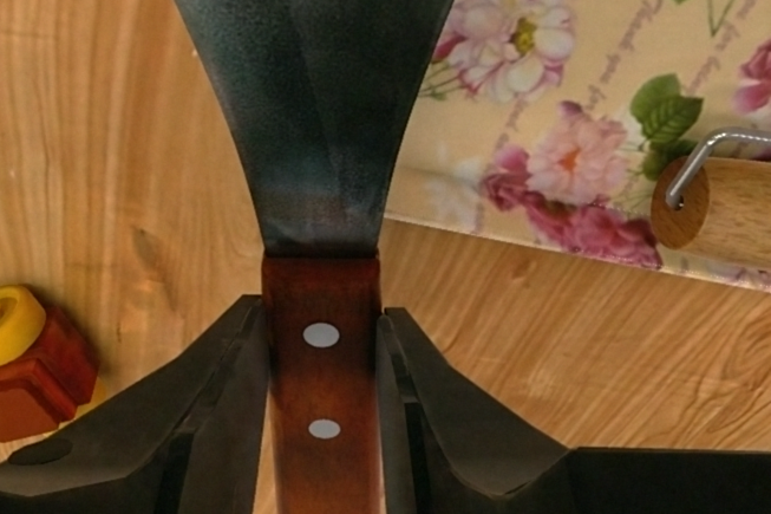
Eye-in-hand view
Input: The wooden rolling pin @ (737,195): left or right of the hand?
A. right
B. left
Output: A.
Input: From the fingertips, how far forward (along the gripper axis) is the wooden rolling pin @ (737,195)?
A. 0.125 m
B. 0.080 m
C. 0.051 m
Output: C.
